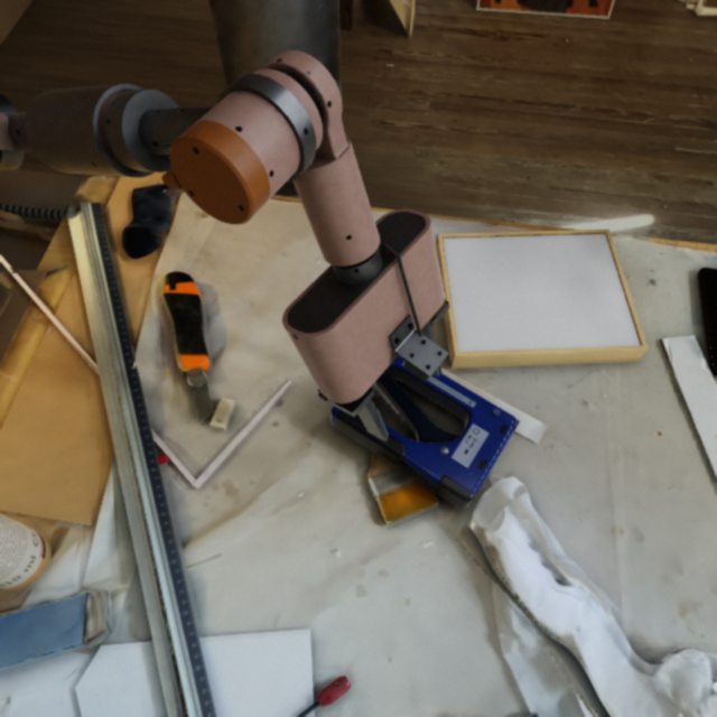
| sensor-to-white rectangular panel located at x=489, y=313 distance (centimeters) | 68.2 |
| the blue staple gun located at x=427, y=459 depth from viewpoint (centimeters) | 58.6 |
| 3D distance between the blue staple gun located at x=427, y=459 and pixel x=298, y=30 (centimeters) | 50.4 |
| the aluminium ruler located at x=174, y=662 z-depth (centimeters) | 51.7 |
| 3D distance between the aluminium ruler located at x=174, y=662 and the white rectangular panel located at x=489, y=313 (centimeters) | 47.5 |
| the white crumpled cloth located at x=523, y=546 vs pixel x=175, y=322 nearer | white crumpled cloth located at x=523, y=546 |
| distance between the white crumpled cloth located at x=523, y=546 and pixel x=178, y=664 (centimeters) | 32.9 |
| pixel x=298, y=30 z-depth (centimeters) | 67.8 |
